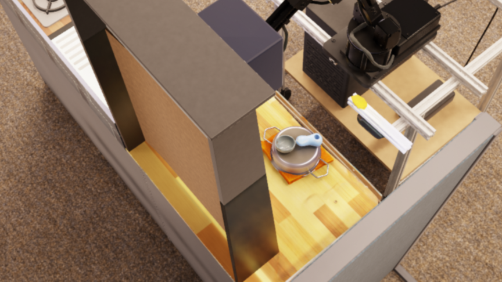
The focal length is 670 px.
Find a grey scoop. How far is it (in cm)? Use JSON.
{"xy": [287, 143], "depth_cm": 122.3}
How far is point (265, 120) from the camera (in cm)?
129.7
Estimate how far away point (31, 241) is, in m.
1.765
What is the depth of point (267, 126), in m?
1.290
